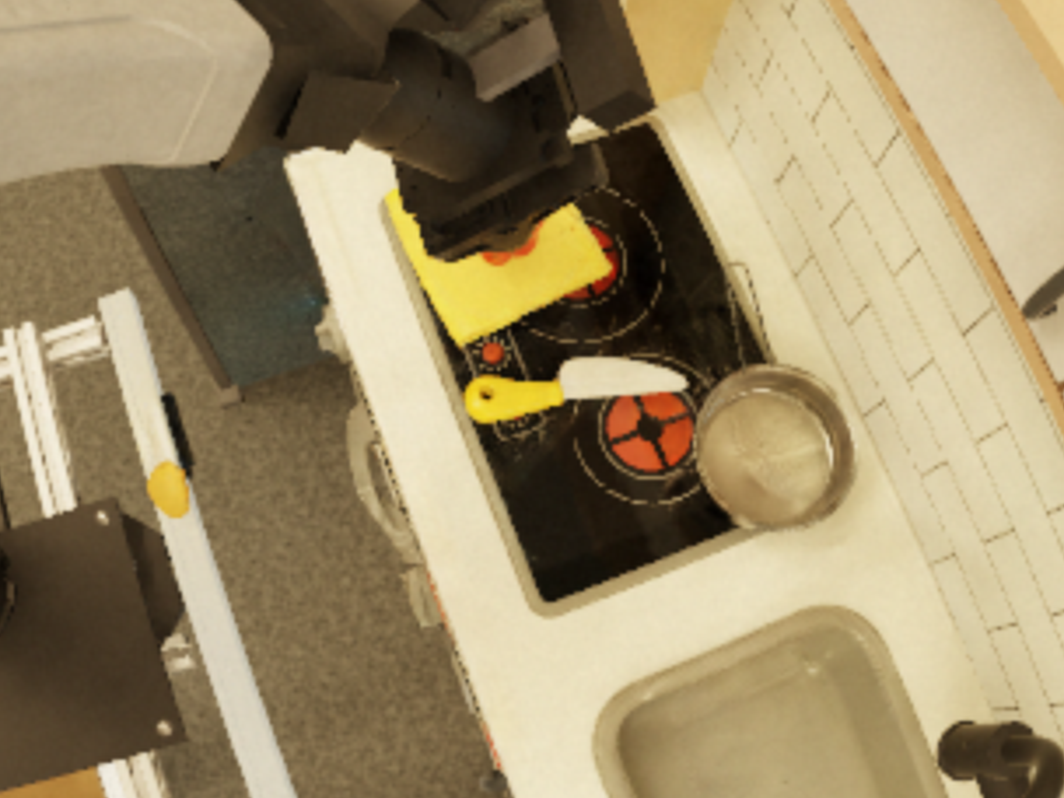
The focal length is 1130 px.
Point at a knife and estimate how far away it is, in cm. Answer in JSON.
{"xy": [502, 407], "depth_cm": 64.0}
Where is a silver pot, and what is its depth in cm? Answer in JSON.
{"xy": [810, 446], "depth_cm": 64.4}
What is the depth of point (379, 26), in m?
0.431
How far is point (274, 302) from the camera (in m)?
1.206
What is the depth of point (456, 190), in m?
0.540
